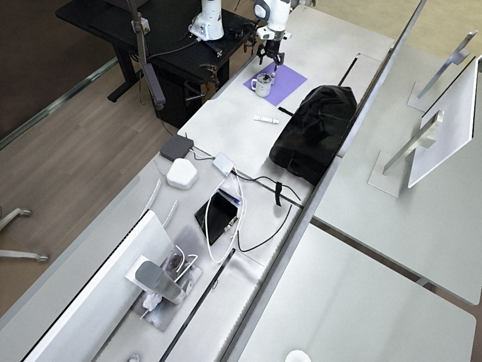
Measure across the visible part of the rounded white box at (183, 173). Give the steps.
Actual size ≈ 13.7 cm
Edge pixels: (175, 187), (190, 162)
Size in pixels = √((190 - 175)² + (187 - 162)²) = 29 px
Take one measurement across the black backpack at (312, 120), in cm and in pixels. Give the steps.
Actual size ≈ 43.3 cm
Edge pixels: (286, 170), (331, 85)
Size in pixels = √((331 - 286)² + (170 - 85)²) = 96 px
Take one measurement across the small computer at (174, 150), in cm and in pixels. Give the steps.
Actual size ≈ 14.6 cm
Edge pixels: (168, 159), (184, 137)
Size in pixels = √((184 - 168)² + (159 - 137)²) = 27 px
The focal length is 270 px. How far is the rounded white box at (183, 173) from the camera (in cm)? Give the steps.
Distance = focal length · actual size / size in pixels = 270 · 13.7 / 29 = 127.6 cm
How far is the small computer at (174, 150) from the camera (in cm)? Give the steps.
Distance = focal length · actual size / size in pixels = 270 · 14.6 / 27 = 146.0 cm
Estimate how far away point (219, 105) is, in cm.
159.6
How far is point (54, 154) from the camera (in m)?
2.214
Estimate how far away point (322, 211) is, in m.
1.303
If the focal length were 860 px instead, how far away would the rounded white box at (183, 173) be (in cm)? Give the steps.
Distance = focal length · actual size / size in pixels = 860 · 13.7 / 29 = 406.3 cm
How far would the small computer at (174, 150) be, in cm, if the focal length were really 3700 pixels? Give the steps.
Distance = focal length · actual size / size in pixels = 3700 · 14.6 / 27 = 2000.7 cm
